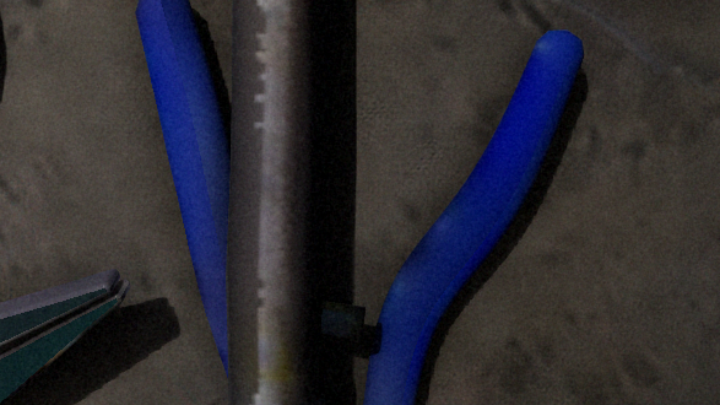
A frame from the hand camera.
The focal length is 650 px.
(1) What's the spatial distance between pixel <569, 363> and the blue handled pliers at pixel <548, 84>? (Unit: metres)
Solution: 0.065
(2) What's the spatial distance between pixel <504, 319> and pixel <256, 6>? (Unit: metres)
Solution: 0.085
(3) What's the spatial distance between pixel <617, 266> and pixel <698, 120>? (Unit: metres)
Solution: 0.036
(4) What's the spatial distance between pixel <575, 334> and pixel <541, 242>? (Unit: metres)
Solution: 0.022
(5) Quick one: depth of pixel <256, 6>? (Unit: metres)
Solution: 0.107
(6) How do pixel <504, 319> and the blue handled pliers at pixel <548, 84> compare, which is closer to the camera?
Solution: blue handled pliers at pixel <548, 84>
